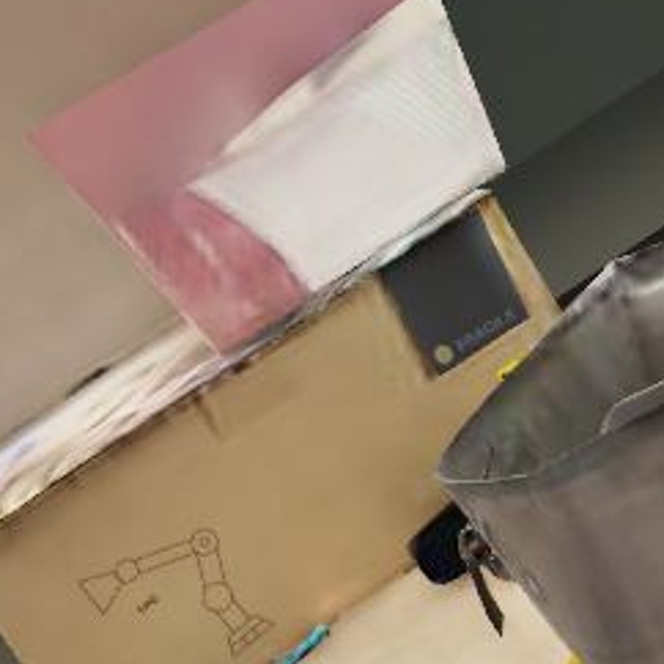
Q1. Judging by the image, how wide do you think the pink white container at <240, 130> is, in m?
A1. 0.33 m

